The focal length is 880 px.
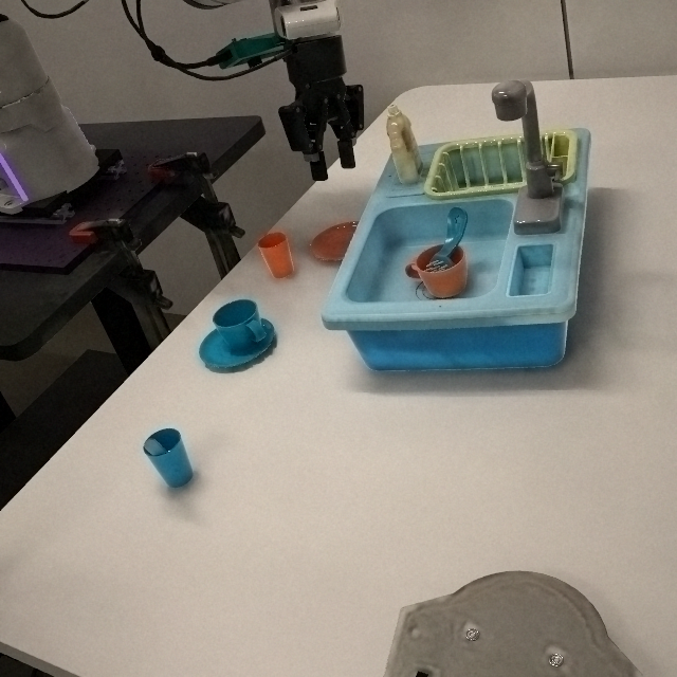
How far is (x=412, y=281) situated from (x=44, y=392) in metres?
1.211

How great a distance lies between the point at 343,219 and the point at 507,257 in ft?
1.371

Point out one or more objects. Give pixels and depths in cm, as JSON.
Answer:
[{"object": "blue cup", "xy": [170, 439], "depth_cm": 94.0}, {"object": "yellow green basket", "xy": [474, 190], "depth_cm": 106.1}, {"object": "orange cup", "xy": [270, 251], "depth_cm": 119.1}, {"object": "blue toy utensil", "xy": [453, 237], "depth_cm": 102.5}, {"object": "grey toy faucet", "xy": [520, 102], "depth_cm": 81.6}, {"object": "cream toy", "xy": [410, 174], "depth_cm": 111.2}]

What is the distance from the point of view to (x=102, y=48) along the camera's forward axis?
1.987 m

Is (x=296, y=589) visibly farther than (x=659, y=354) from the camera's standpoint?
No

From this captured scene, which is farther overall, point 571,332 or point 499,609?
point 571,332

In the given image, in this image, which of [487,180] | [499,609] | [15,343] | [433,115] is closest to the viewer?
[499,609]

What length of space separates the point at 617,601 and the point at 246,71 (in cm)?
69.9

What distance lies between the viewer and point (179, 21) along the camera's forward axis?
183.3cm

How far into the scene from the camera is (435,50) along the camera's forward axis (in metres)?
1.593

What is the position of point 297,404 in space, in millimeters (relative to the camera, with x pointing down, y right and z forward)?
(75, -46, 996)

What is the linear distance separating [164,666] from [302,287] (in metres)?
0.567

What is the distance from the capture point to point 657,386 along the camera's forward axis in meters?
0.875

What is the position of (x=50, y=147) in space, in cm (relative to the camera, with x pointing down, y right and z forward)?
(-26.7, -40.3, 123.4)

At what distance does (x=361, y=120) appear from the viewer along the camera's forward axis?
1172 mm

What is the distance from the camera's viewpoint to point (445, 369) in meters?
0.973

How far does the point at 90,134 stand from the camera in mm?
1559

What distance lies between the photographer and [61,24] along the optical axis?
2001 mm
